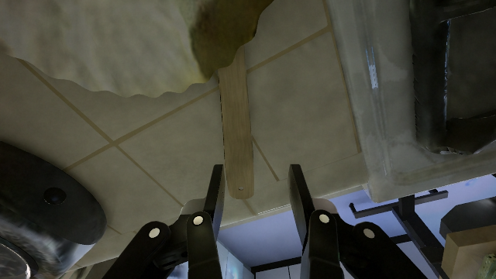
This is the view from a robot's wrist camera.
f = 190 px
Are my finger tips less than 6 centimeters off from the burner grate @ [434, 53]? no
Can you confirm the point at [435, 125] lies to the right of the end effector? yes
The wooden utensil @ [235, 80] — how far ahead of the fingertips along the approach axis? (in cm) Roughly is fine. Counting only the direction the gripper points, the wooden utensil @ [235, 80] is ahead of the jaw tips by 3 centimeters.
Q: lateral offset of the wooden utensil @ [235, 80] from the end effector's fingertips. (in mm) Measured sideways from the fingers, the position of the wooden utensil @ [235, 80] is 15 millimeters left.
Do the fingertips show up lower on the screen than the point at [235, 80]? Yes.
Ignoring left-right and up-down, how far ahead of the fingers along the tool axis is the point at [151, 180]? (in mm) The point at [151, 180] lies ahead of the gripper tips, along the gripper axis, by 35 millimeters.
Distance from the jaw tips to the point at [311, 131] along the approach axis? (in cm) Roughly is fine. The remaining forward travel before the fingers are even with the point at [311, 131] is 3 centimeters.
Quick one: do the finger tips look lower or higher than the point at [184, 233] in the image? The finger tips are higher in the image.
